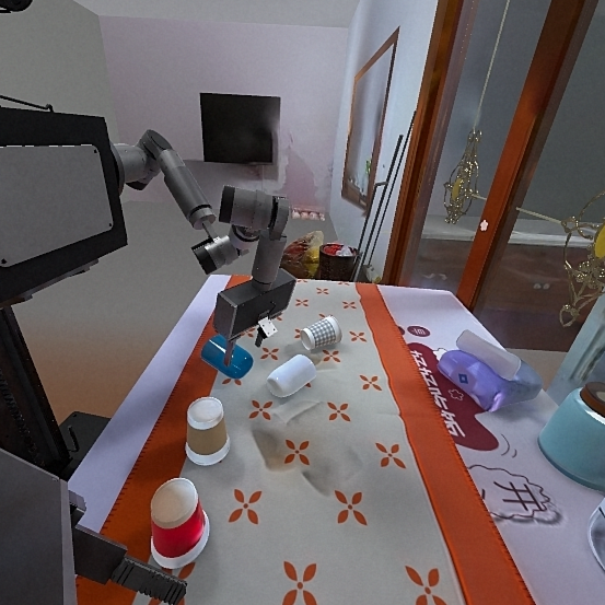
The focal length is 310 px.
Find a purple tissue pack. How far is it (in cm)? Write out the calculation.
Location: (516, 382)
Opposite edges: (470, 397), (509, 352)
Apparent span = sqrt((509 - 470)^2 + (397 - 352)^2) = 60 px
True span ≈ 12.3 cm
Distance from the camera = focal length * true span / apparent span = 310 * 12.3 / 60 = 63.5 cm
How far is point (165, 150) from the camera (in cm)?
73.1
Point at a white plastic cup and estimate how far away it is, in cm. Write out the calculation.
Location: (280, 385)
Opposite edges: (270, 391), (312, 362)
Apparent span = sqrt((312 - 270)^2 + (391 - 362)^2) = 51 px
True span ≈ 10.6 cm
Distance from the camera = focal length * true span / apparent span = 310 * 10.6 / 51 = 64.4 cm
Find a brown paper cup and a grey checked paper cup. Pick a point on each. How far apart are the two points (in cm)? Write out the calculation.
Brown paper cup: at (206, 417), depth ≈ 48.9 cm
Grey checked paper cup: at (316, 335), depth ≈ 76.2 cm
Gap in the image plane ≈ 21.9 cm
Depth gap = 76.2 - 48.9 = 27.3 cm
Straight-line distance = sqrt(gap in the image plane^2 + depth gap^2) = sqrt(21.9^2 + 27.3^2) = 35.0 cm
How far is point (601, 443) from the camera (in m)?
0.472
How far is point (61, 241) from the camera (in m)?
0.478
